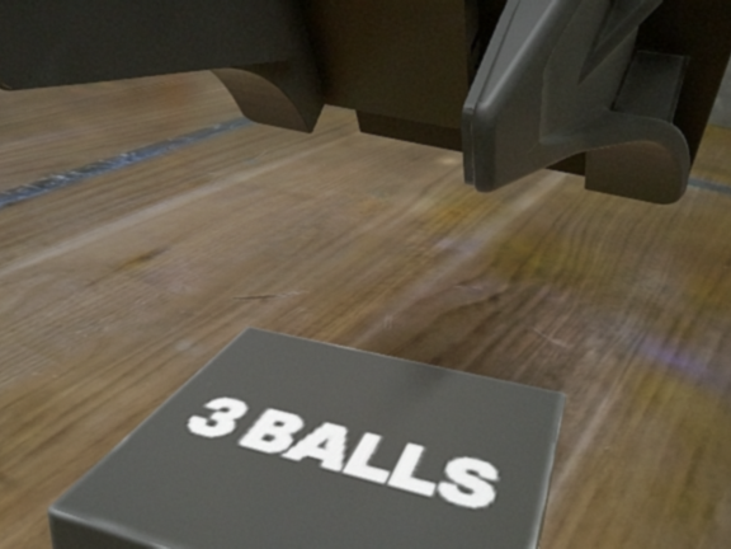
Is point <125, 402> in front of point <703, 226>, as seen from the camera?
Yes.

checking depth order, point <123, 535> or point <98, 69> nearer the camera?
point <123, 535>

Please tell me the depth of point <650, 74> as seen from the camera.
The depth is 14.8 centimeters.

